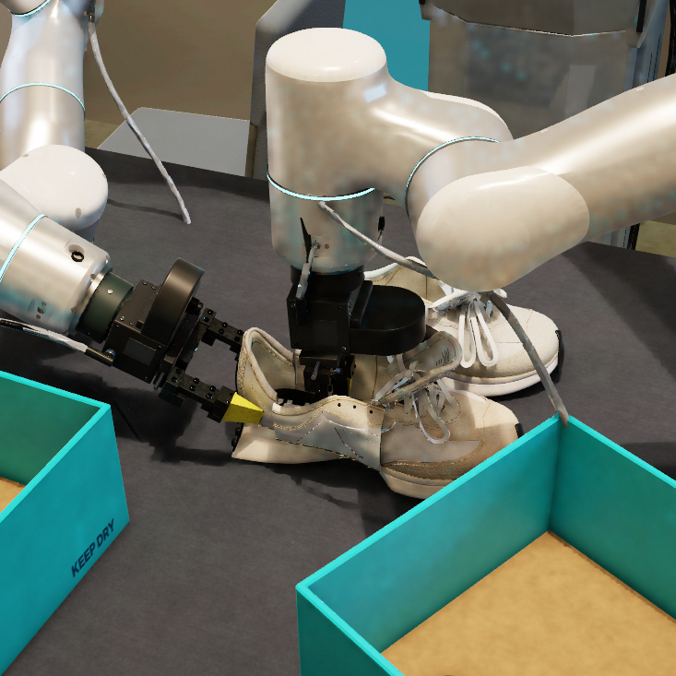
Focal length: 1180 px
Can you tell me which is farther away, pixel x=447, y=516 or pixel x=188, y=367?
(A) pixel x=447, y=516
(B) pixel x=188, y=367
B
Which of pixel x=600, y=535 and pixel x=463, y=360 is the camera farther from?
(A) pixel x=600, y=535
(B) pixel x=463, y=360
B
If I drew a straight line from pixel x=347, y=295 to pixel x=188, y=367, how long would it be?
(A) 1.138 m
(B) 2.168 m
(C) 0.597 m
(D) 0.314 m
D
